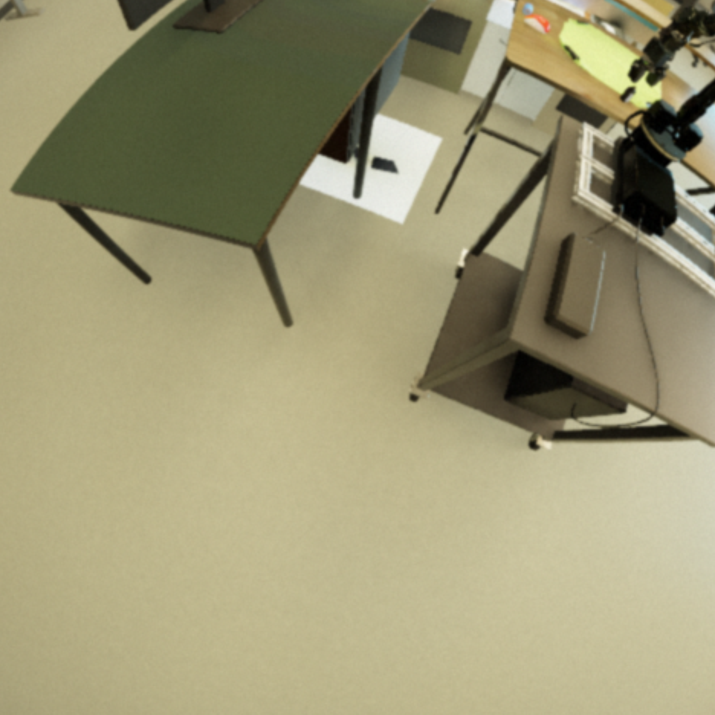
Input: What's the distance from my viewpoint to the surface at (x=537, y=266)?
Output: 49.2 cm
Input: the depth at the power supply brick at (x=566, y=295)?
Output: 44.9 cm
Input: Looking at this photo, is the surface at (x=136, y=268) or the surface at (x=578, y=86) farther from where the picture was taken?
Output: the surface at (x=136, y=268)
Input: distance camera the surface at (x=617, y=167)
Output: 49.2 cm
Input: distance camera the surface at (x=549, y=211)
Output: 51.1 cm
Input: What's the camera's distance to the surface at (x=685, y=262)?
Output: 50.1 cm
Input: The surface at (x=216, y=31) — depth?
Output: 63.2 cm
